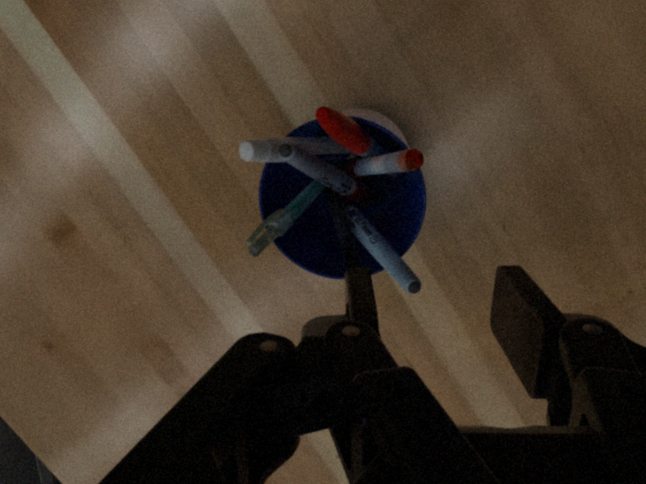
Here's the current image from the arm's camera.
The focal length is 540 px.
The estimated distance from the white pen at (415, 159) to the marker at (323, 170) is 63 millimeters.
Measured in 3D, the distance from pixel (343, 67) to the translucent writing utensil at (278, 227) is 123 millimeters.
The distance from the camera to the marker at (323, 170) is 252 millimeters.
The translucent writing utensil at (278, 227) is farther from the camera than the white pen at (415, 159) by 61 millimeters.
